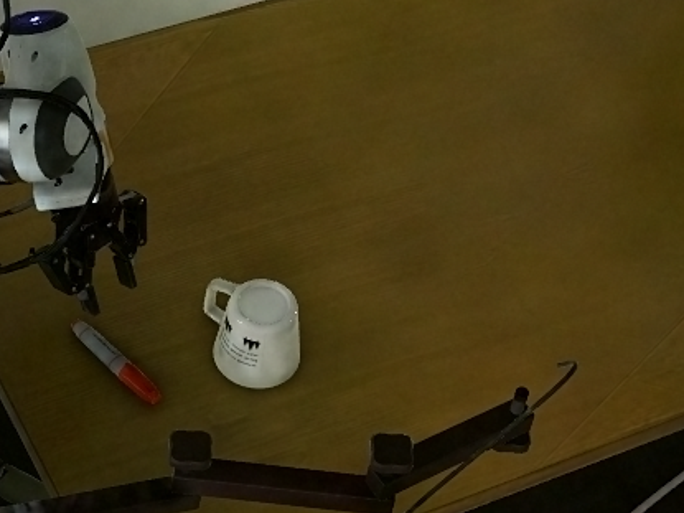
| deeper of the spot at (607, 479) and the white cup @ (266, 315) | the spot at (607, 479) |
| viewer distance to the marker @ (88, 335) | 2.5 meters |
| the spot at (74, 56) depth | 2.3 meters |
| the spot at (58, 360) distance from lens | 2.5 meters |
